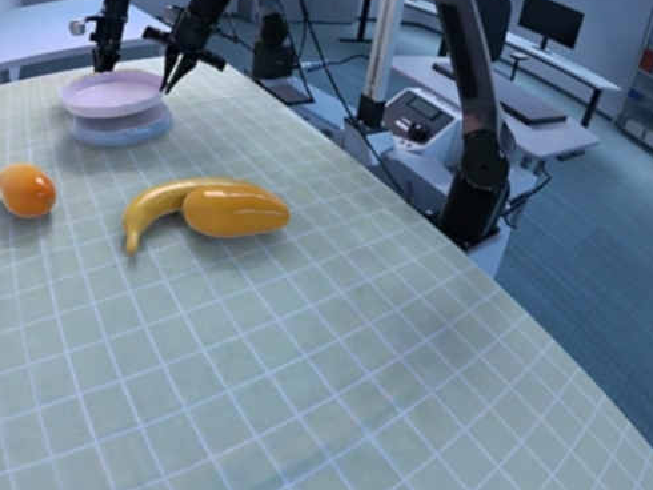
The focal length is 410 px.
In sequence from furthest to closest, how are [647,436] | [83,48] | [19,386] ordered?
[647,436]
[83,48]
[19,386]

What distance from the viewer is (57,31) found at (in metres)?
1.151

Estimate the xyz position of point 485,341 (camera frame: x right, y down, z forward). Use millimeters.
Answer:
(174, 104, 417)

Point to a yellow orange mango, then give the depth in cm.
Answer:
(213, 213), 42.5 cm

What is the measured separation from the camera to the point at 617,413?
1.192ft

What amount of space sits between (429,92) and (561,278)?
1.382 meters

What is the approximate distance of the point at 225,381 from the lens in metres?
0.329

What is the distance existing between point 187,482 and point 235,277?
21.9 cm

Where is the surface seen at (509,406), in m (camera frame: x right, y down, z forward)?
(0.182, 0.157, 0.357)

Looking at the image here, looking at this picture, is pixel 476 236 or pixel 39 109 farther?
pixel 39 109

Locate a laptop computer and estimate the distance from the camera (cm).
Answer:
(521, 99), 92.2 cm

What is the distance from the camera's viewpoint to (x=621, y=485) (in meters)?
0.295

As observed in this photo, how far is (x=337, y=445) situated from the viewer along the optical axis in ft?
0.990

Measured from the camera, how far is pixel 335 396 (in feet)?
1.115

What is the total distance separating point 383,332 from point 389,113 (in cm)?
60.0

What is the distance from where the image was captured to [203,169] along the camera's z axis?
1.858 feet

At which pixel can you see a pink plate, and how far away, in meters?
[141,92], 0.615 meters

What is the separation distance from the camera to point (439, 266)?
0.497 m

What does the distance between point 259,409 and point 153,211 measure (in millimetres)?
259

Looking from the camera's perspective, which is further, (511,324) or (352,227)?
(352,227)
